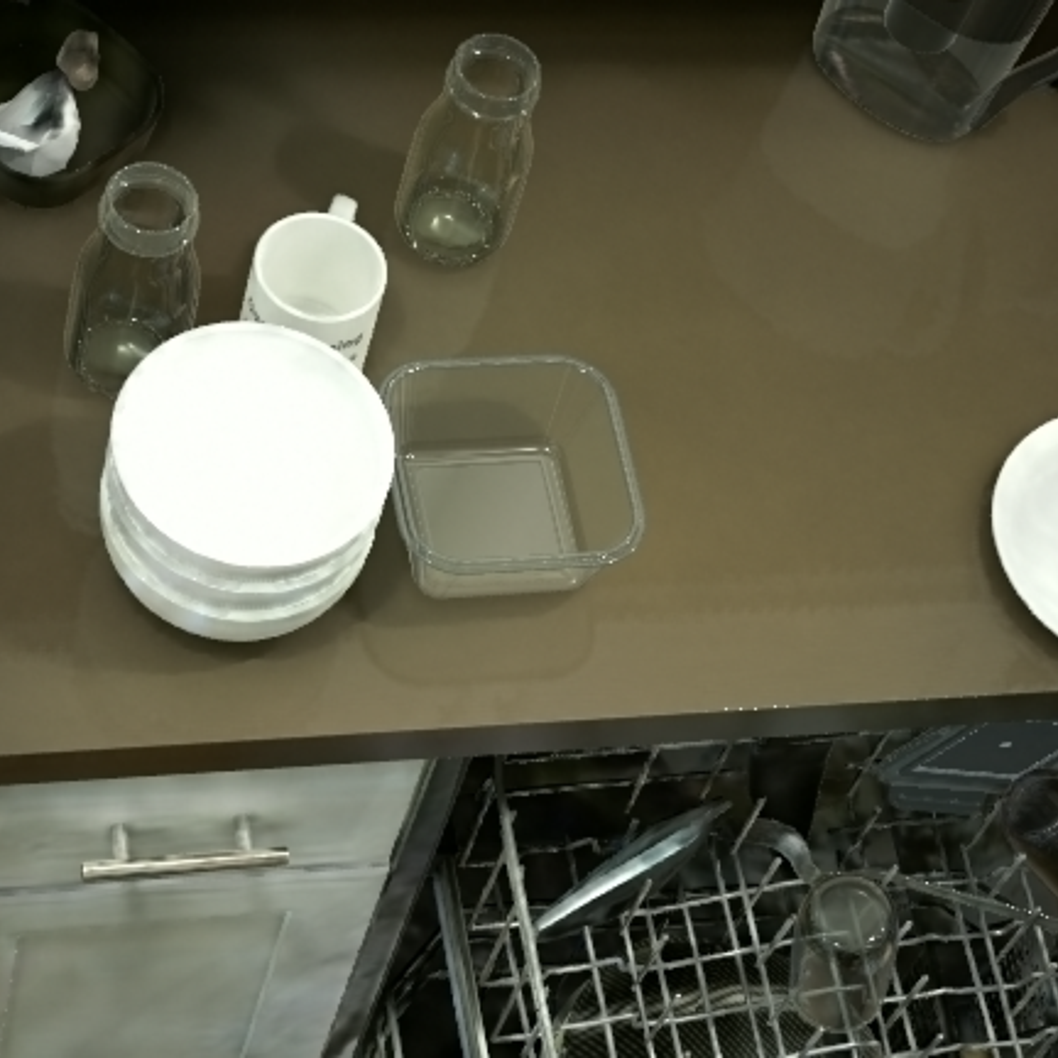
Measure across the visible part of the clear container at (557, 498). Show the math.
Actual span ≈ 14.7 cm
Opposite edges: (498, 355), (530, 592)
Apparent span = √((530 - 498)² + (592 - 355)²) = 239 px
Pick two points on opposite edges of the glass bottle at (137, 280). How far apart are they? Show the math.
Actual span ≈ 7.4 cm
Opposite edges: (76, 268), (198, 293)
Apparent span = √((198 - 76)² + (293 - 268)²) = 125 px
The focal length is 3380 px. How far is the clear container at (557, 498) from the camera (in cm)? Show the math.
Distance = focal length · actual span / apparent span = 3380 · 14.7 / 239 = 207.9 cm
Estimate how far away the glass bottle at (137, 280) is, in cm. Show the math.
Distance = focal length · actual span / apparent span = 3380 · 7.4 / 125 = 200.1 cm
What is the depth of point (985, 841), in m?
2.738
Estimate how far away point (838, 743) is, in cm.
296.2
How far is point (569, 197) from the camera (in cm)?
223.6
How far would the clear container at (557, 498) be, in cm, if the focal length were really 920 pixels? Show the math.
Distance = focal length · actual span / apparent span = 920 · 14.7 / 239 = 56.6 cm
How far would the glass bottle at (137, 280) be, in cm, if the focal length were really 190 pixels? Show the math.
Distance = focal length · actual span / apparent span = 190 · 7.4 / 125 = 11.2 cm
